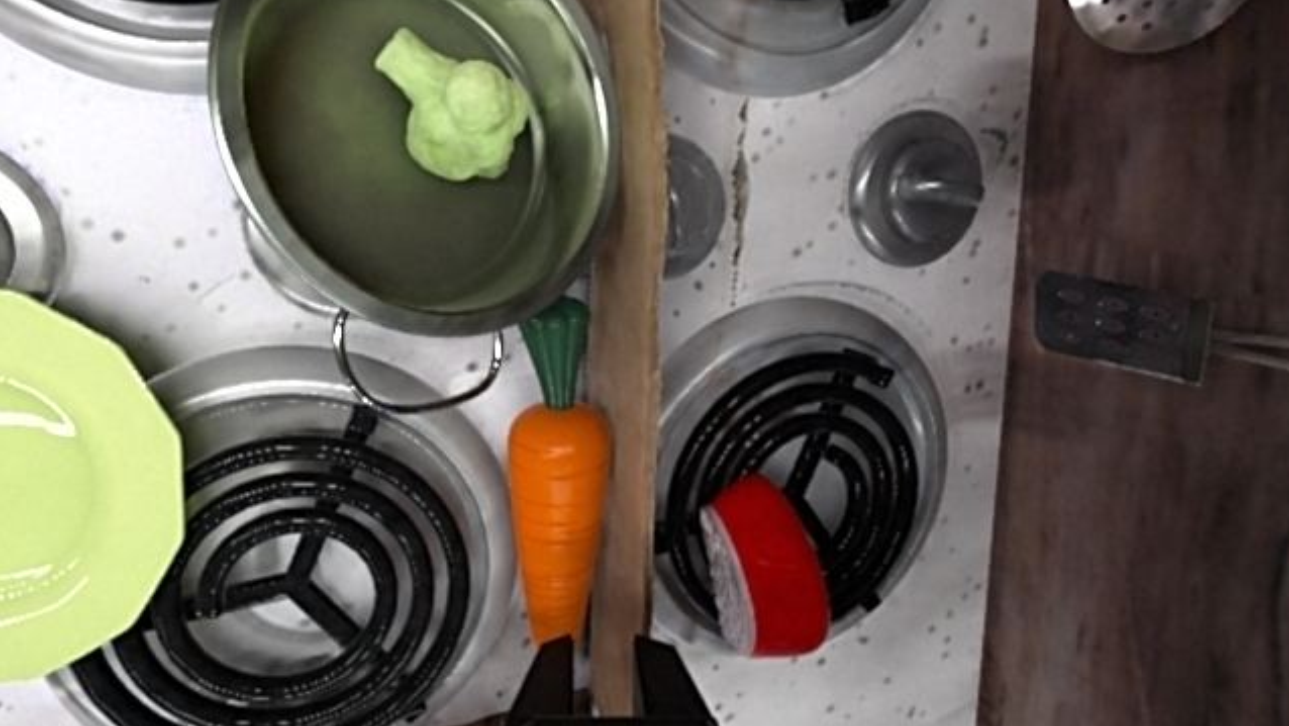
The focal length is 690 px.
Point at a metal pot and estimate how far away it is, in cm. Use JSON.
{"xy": [314, 59], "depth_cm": 15.8}
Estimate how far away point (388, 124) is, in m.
0.168
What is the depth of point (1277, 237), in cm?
17.7
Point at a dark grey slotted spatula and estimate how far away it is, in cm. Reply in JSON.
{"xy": [1049, 324], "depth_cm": 21.6}
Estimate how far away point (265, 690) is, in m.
0.184
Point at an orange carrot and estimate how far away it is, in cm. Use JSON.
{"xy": [570, 474], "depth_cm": 18.4}
